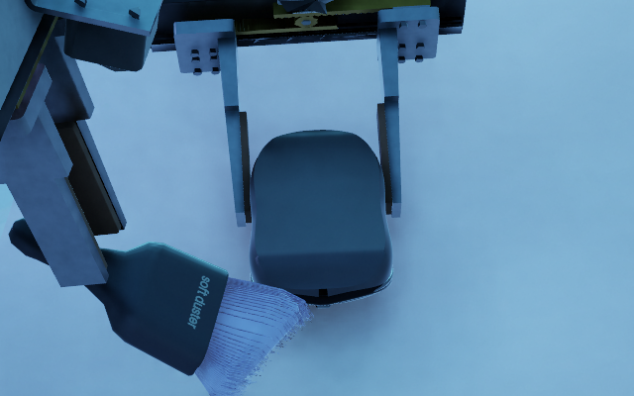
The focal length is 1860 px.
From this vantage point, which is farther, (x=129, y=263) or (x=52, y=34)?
(x=129, y=263)

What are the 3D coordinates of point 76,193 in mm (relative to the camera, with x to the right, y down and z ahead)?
(-79, -1, 610)

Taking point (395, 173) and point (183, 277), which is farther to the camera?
point (395, 173)

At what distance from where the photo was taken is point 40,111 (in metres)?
0.56

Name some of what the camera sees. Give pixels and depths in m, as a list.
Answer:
- black computer mouse (326,213): 0.756 m
- small black brush (160,298): 0.616 m

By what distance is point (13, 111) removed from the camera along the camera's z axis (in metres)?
0.52

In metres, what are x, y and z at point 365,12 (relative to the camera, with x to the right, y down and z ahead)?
(0.021, -0.081, 0.807)

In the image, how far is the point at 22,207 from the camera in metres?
0.58

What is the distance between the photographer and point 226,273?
25.12 inches

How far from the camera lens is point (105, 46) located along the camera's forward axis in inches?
21.37

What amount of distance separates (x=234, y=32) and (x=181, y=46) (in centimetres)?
2.5

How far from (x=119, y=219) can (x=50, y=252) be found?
3.2 cm

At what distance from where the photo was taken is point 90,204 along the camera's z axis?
61.2 centimetres

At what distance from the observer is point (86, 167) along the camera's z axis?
601 mm

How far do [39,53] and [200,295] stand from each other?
0.12 meters

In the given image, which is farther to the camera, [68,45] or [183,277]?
[183,277]

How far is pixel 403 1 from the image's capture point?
2.643ft
